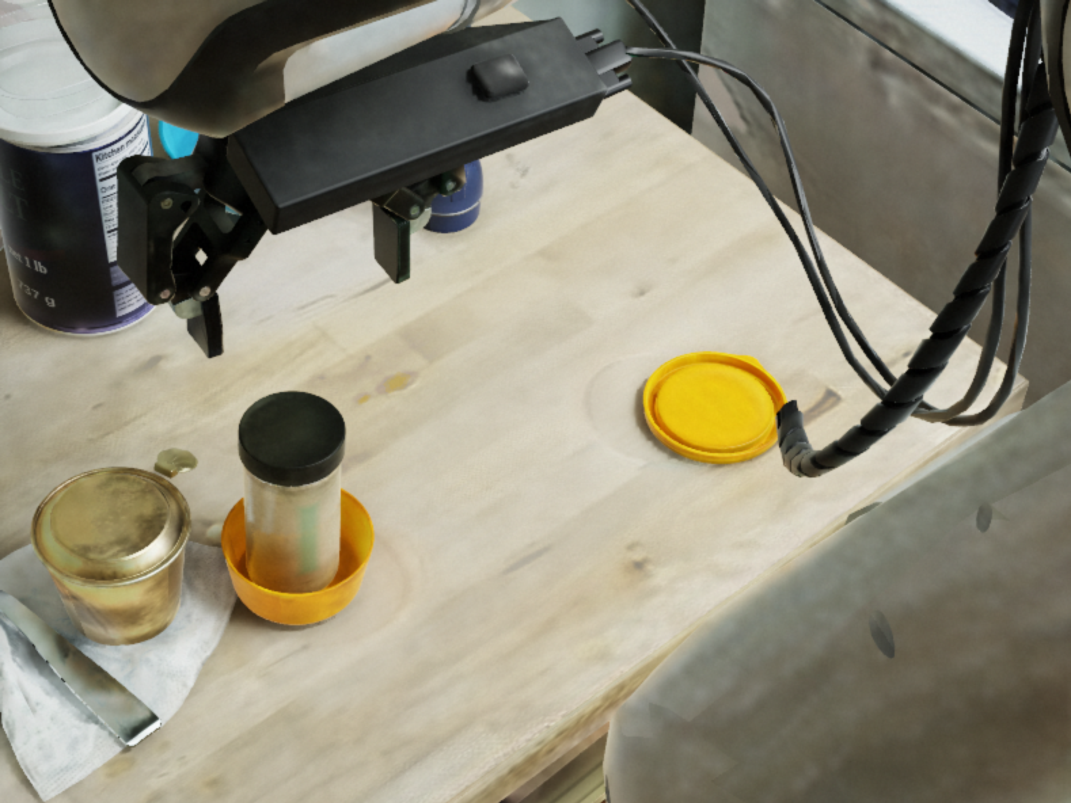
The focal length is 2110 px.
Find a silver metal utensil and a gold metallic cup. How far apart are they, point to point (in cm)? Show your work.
Silver metal utensil: at (97, 693), depth ≈ 100.0 cm
Gold metallic cup: at (102, 552), depth ≈ 97.9 cm
Gap across the image ≈ 6.9 cm
Depth gap = 100.0 - 97.9 = 2.1 cm
Straight-line distance = √(gap across the image² + depth gap²) = √(6.9² + 2.1²) = 7.2 cm
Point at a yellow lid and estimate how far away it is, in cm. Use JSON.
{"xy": [735, 411], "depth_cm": 117.0}
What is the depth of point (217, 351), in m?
0.903
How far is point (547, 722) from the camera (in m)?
1.027
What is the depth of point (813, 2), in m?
1.502
